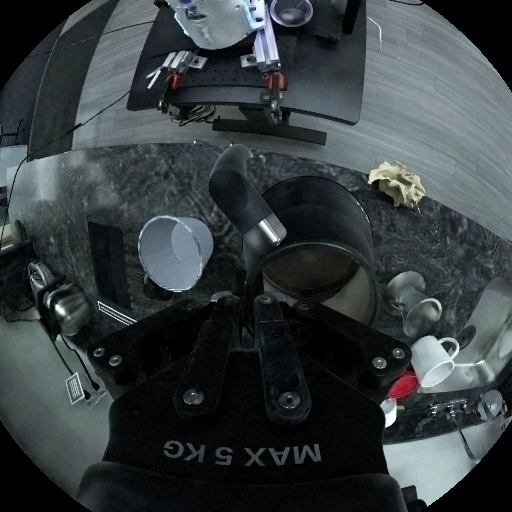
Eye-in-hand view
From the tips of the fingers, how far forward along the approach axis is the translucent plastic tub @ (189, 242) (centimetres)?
About 21.3 cm.

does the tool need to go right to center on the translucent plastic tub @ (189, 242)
no

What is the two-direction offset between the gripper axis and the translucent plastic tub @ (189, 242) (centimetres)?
It's 11.3 cm to the left and 3.2 cm down.

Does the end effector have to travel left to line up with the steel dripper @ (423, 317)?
no

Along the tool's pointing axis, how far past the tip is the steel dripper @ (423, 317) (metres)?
Looks like 0.078 m.

